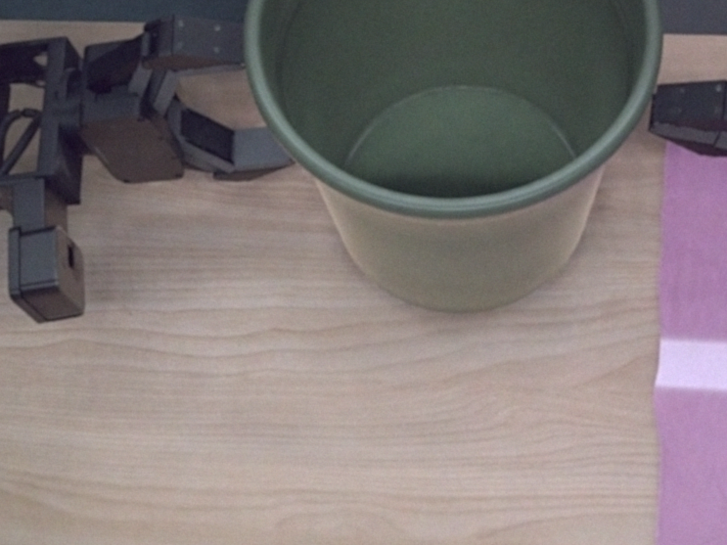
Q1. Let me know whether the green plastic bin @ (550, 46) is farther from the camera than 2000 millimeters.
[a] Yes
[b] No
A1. [b] No

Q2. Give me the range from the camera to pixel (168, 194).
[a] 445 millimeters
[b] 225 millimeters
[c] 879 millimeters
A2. [c] 879 millimeters

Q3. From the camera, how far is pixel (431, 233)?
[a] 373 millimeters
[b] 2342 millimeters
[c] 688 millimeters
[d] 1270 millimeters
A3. [c] 688 millimeters

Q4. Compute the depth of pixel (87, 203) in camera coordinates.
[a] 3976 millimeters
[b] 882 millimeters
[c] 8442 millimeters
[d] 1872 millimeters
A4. [b] 882 millimeters

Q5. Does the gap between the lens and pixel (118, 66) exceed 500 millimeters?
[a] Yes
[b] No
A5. [a] Yes

